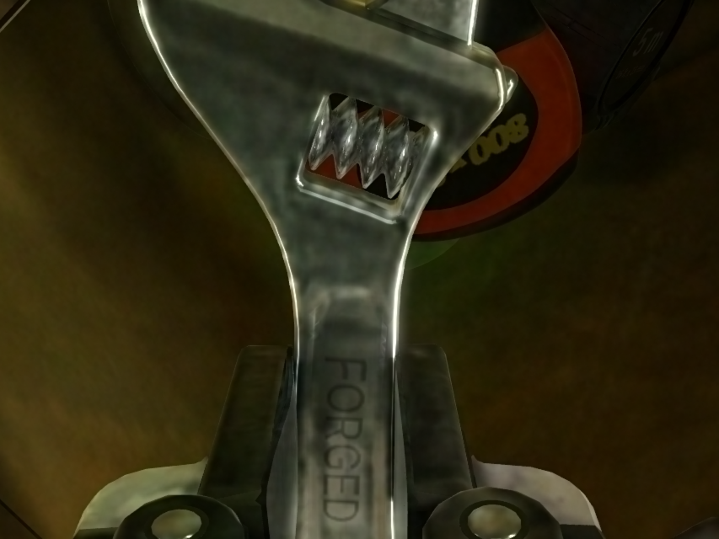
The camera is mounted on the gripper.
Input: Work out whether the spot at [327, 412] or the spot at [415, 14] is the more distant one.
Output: spot at [327, 412]
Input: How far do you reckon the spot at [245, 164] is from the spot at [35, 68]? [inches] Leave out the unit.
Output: 6.2
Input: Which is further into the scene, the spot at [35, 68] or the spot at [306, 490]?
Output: spot at [35, 68]
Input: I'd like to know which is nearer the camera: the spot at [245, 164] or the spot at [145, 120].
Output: spot at [245, 164]
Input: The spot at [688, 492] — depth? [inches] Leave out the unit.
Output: 7.9
